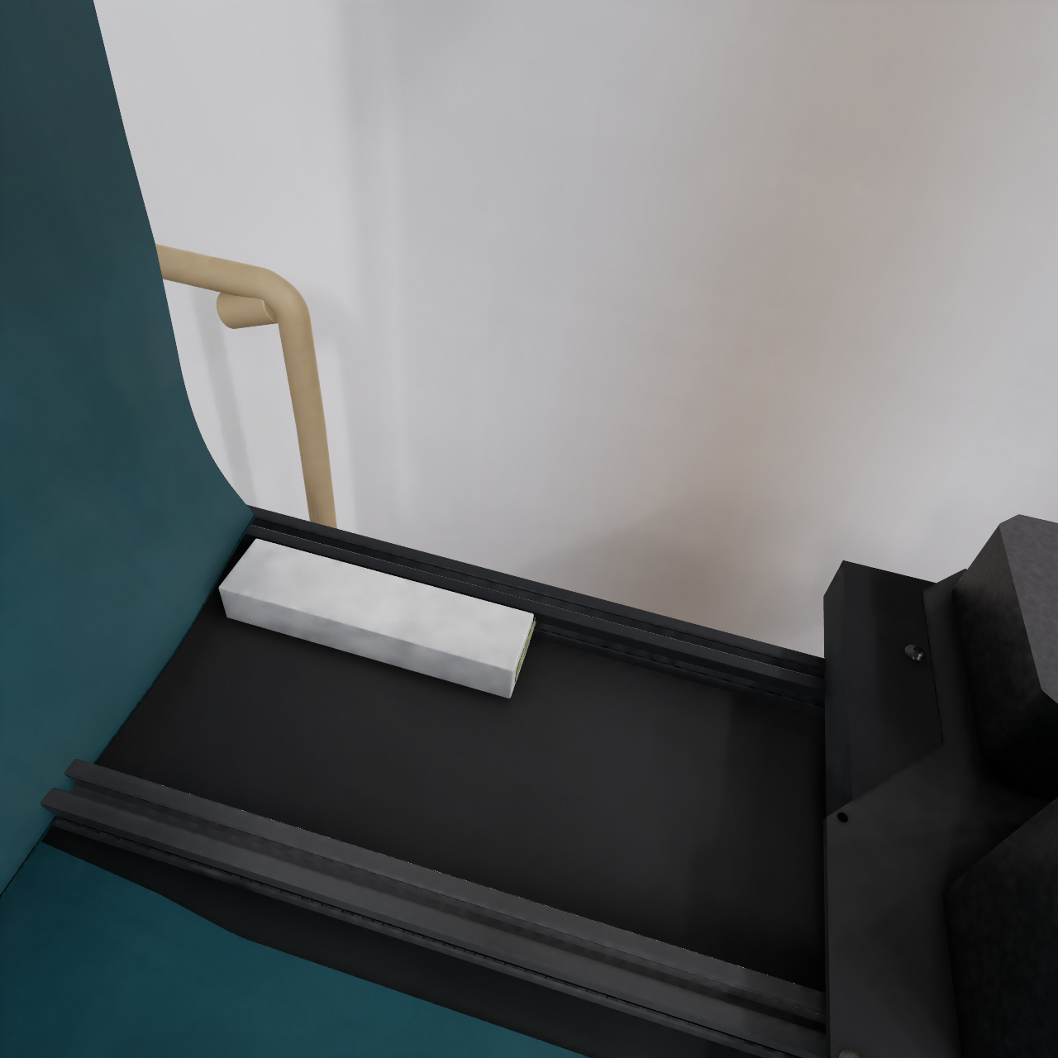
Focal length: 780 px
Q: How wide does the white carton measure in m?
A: I'd put it at 0.041 metres.
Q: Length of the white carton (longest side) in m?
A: Looks like 0.146 metres.
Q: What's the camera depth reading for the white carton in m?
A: Somewhere near 0.356 metres.
